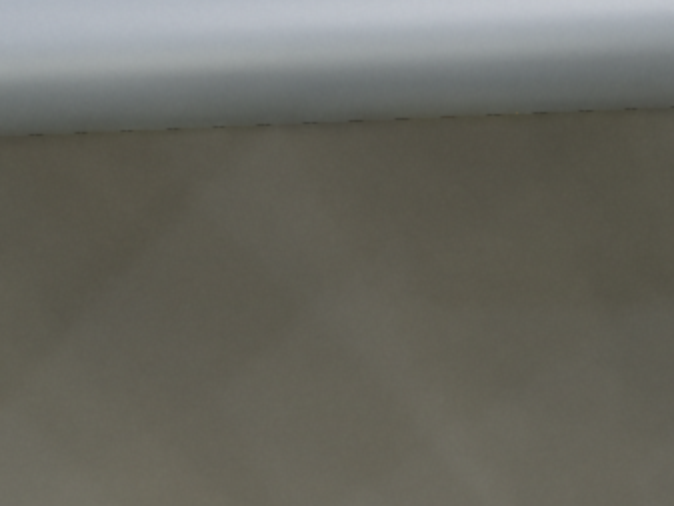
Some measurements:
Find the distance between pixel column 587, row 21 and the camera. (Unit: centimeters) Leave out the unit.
4.3
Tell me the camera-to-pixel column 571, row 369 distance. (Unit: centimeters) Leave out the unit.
5.0
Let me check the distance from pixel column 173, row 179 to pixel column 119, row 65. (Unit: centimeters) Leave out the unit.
0.3
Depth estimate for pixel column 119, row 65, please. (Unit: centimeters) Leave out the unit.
4.3
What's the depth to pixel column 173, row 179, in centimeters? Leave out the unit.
4.4
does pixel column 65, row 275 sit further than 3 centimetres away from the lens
yes
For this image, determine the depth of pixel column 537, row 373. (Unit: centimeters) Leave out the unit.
5.0
